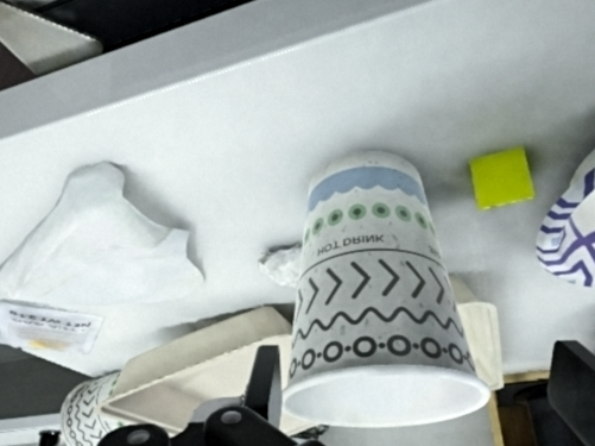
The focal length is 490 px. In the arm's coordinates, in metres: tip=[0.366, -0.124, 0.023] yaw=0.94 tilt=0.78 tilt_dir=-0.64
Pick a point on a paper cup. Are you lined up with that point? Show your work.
Paper cup: at (350, 347)
Spot straight below the gripper: (383, 117)
Error right in the image ≈ -0.018 m
Error up in the image ≈ -0.012 m
Image right, in the arm's axes = (cos(yaw), sin(yaw)) = (cos(0.94), sin(0.94)) = (0.590, 0.808)
Image up, in the arm's axes = (-sin(yaw), cos(yaw)) = (-0.808, 0.590)
Move = error right × image right + error up × image up = -0.018 × (0.590, 0.808) + (-0.012) × (-0.808, 0.590) = (-0.001, -0.022) m
Goal = tip + move = (0.366, -0.124) + (-0.001, -0.022) = (0.365, -0.146) m
Distance to move = √((-0.001)² + (-0.022)²) = 0.022 m
Lined up (within 0.02 m)? 0.022 ≥ 0.02, so no
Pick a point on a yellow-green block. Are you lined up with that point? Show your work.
Yellow-green block: at (512, 171)
Spot straight below the gripper: (383, 117)
Error right in the image ≈ 0.063 m
Error up in the image ≈ -0.022 m
Image right, in the arm's axes = (cos(yaw), sin(yaw)) = (cos(0.94), sin(0.94)) = (0.590, 0.808)
Image up, in the arm's axes = (-sin(yaw), cos(yaw)) = (-0.808, 0.590)
Move = error right × image right + error up × image up = 0.063 × (0.590, 0.808) + (-0.022) × (-0.808, 0.590) = (0.055, 0.038) m
Goal = tip + move = (0.366, -0.124) + (0.055, 0.038) = (0.421, -0.086) m
Distance to move = √(0.055² + 0.038²) = 0.067 m
Lined up (within 0.02 m)? 0.067 ≥ 0.02, so no
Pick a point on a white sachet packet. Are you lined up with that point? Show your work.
White sachet packet: at (68, 335)
Spot straight below the gripper: (383, 117)
Error right in the image ≈ -0.253 m
Error up in the image ≈ -0.249 m
Image right, in the arm's axes = (cos(yaw), sin(yaw)) = (cos(0.94), sin(0.94)) = (0.590, 0.808)
Image up, in the arm's axes = (-sin(yaw), cos(yaw)) = (-0.808, 0.590)
Move = error right × image right + error up × image up = -0.253 × (0.590, 0.808) + (-0.249) × (-0.808, 0.590) = (0.052, -0.351) m
Goal = tip + move = (0.366, -0.124) + (0.052, -0.351) = (0.418, -0.475) m
Distance to move = √(0.052² + (-0.351)²) = 0.355 m
Lined up (within 0.02 m)? 0.355 ≥ 0.02, so no
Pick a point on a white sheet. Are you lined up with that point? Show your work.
White sheet: at (62, 267)
Spot straight below the gripper: (383, 117)
Error right in the image ≈ -0.177 m
Error up in the image ≈ -0.086 m
Image right, in the arm's axes = (cos(yaw), sin(yaw)) = (cos(0.94), sin(0.94)) = (0.590, 0.808)
Image up, in the arm's axes = (-sin(yaw), cos(yaw)) = (-0.808, 0.590)
Move = error right × image right + error up × image up = -0.177 × (0.590, 0.808) + (-0.086) × (-0.808, 0.590) = (-0.035, -0.194) m
Goal = tip + move = (0.366, -0.124) + (-0.035, -0.194) = (0.331, -0.318) m
Distance to move = √((-0.035)² + (-0.194)²) = 0.197 m
Lined up (within 0.02 m)? 0.197 ≥ 0.02, so no
